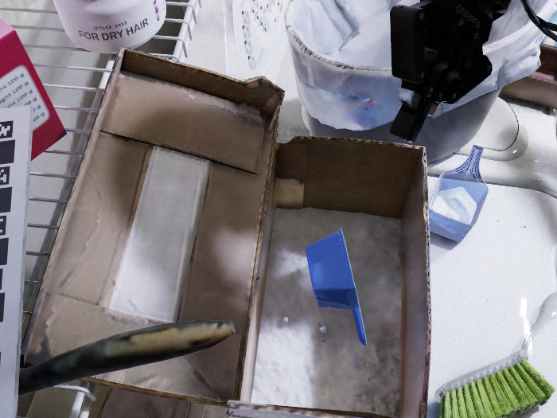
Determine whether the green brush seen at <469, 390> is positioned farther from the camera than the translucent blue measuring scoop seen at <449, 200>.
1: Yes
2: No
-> 2: No
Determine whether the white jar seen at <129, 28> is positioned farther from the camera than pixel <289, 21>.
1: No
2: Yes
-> 1: No
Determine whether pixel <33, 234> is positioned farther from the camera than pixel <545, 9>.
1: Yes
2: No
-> 1: Yes
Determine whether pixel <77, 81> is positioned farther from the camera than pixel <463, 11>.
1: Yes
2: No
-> 1: Yes
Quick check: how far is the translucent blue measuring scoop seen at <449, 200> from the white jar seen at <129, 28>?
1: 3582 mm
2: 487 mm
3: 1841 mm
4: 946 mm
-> 2: 487 mm
